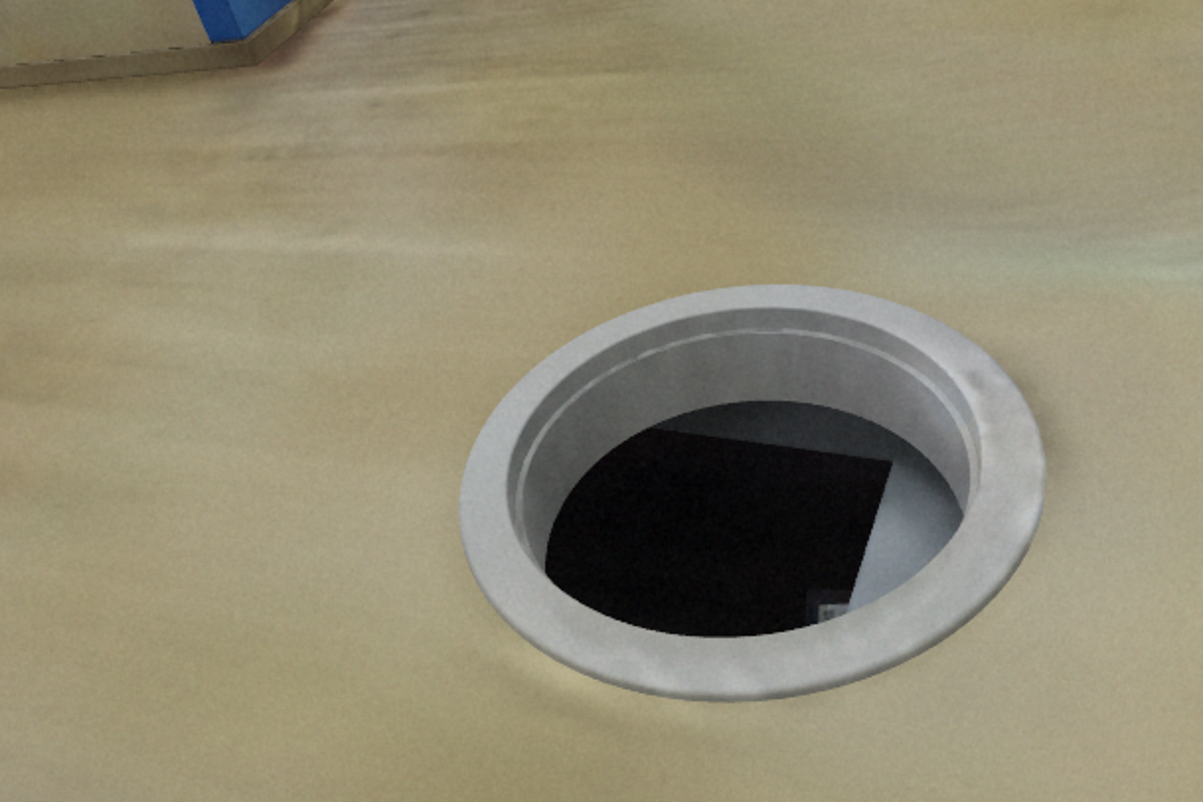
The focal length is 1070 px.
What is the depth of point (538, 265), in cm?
23.8
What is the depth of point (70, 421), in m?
0.236
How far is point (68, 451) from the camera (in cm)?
22.7
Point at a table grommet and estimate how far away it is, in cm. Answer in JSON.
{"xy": [708, 344], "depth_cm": 20.9}
